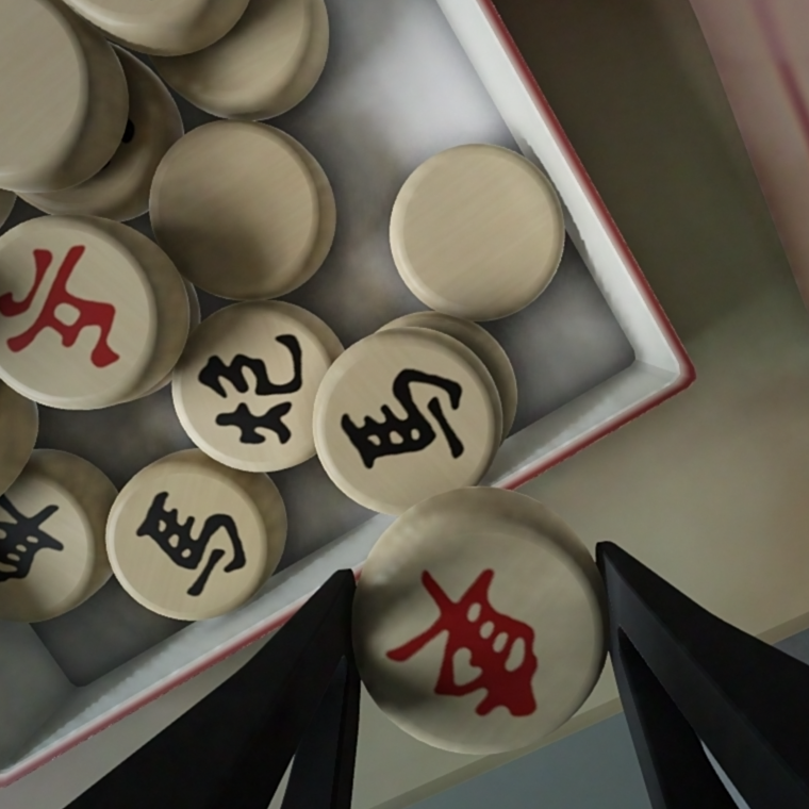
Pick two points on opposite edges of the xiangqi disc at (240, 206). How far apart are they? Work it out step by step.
Physical span ≈ 4.6 cm
Opposite edges: (185, 134), (300, 285)
Span in the image = √((300 − 185)² + (285 − 134)²) = 190 px
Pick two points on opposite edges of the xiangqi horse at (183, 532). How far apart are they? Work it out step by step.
Physical span ≈ 4.5 cm
Opposite edges: (113, 506), (276, 566)
Span in the image = √((276 − 113)² + (566 − 506)²) = 174 px
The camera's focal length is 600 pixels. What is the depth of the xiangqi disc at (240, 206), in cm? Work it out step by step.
Distance = focal length × physical span / span in the image = 600 × 4.6 / 190 = 14.5 cm
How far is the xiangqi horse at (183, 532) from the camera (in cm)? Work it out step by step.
Distance = focal length × physical span / span in the image = 600 × 4.5 / 174 = 15.5 cm
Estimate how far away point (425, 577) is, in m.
0.100
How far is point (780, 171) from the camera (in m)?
0.169
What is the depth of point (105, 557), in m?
0.162
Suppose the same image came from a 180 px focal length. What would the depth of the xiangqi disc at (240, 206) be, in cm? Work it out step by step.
Distance = focal length × physical span / span in the image = 180 × 4.6 / 190 = 4.4 cm
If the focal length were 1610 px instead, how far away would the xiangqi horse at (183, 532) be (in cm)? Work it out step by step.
Distance = focal length × physical span / span in the image = 1610 × 4.5 / 174 = 41.6 cm
